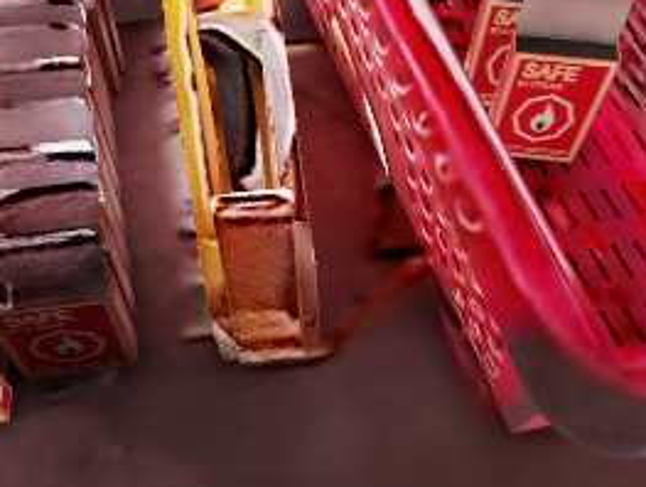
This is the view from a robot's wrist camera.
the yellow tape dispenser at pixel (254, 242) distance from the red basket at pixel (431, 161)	9.8 centimetres
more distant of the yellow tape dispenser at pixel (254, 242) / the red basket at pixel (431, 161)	The yellow tape dispenser
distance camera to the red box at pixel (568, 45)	42.6 centimetres
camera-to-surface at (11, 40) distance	40.3 centimetres
